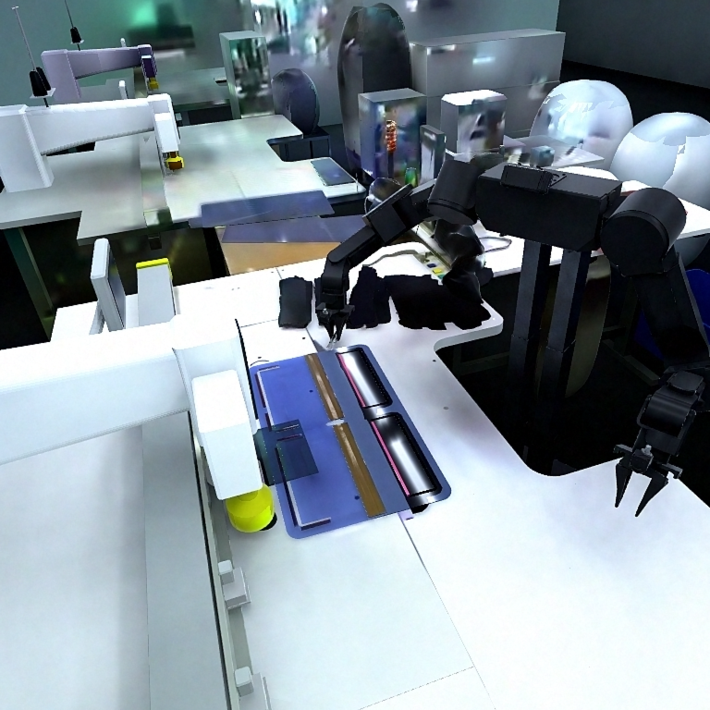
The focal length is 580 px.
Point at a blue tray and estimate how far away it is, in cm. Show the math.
Pixel: (326, 463)
Edge pixels: (267, 454), (411, 418)
Size in pixels = sqrt((411 - 267)^2 + (454 - 418)^2) = 148 px
Real size ≈ 35.5 cm
Depth = focal length * real size / size in pixels = 580 * 35.5 / 148 = 139.1 cm
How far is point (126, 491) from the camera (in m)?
1.267
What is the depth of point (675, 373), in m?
1.117
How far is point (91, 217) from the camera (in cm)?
275.1
